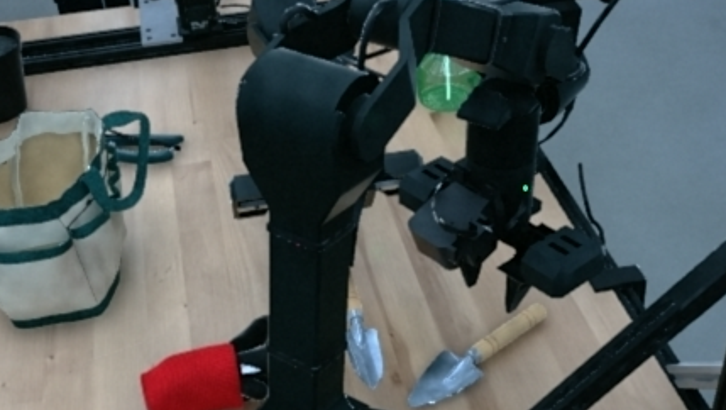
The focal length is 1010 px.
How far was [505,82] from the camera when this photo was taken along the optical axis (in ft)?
2.57

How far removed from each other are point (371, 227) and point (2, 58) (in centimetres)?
53.1

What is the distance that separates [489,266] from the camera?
3.439ft

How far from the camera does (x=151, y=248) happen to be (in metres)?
1.09

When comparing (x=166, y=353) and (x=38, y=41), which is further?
(x=38, y=41)

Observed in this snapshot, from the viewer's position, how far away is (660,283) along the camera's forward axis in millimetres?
2357

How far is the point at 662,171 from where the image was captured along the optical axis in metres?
2.71

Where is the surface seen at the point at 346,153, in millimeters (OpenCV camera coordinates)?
(-9, -27, 538)

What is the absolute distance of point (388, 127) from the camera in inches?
21.83

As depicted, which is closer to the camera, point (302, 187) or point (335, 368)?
point (302, 187)

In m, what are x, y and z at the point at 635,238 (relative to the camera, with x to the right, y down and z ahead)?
(0.662, 0.081, 2.495)

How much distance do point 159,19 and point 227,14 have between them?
0.327 ft

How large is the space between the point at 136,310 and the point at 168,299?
0.113 ft

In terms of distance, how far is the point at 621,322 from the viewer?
3.198 feet

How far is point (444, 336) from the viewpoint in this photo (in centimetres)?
96.8

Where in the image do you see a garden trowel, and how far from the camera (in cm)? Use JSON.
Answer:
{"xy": [451, 376], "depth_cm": 91.9}

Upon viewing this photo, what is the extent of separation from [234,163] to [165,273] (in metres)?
0.21

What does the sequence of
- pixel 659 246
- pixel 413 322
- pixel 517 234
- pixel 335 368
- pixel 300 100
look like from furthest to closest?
pixel 659 246 → pixel 413 322 → pixel 517 234 → pixel 335 368 → pixel 300 100
